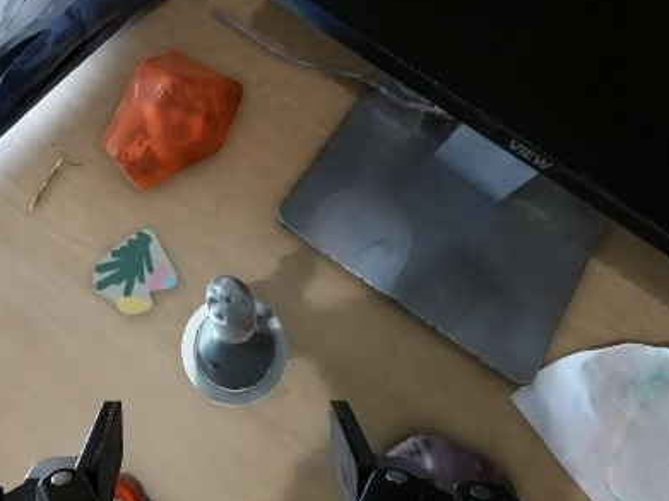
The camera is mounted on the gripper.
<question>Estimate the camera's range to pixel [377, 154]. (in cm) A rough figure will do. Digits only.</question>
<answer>50</answer>
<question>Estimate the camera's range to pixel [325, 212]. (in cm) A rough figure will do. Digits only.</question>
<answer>47</answer>
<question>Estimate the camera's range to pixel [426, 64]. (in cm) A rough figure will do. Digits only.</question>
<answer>31</answer>
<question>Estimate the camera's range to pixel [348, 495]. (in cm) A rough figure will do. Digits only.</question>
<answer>16</answer>
